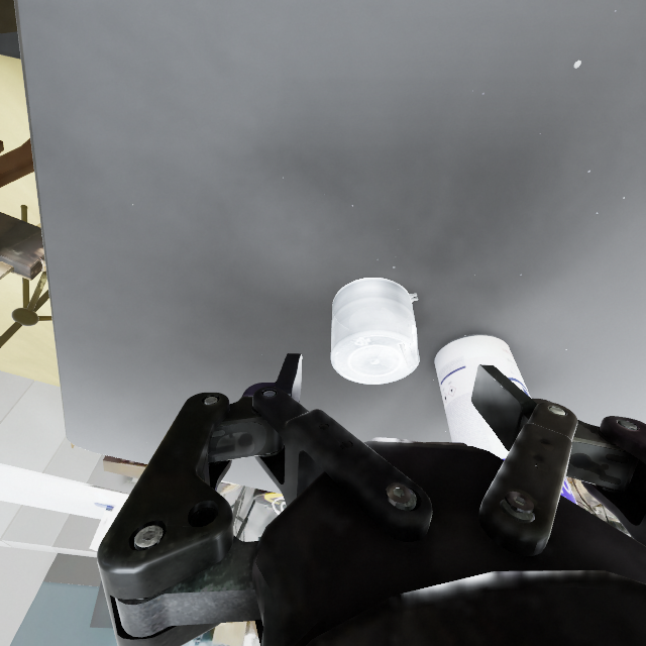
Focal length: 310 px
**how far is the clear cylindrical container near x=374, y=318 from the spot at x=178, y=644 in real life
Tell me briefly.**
About 15.6 centimetres apart.

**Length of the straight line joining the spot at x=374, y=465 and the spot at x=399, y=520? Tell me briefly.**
Just about 1.3 centimetres.

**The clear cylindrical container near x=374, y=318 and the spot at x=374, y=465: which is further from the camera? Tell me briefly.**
The clear cylindrical container near x=374, y=318 is the farther one.

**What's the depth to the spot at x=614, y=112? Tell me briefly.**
I'd say 13.9 centimetres.

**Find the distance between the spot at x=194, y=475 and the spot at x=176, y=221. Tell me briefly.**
Approximately 16.7 centimetres.

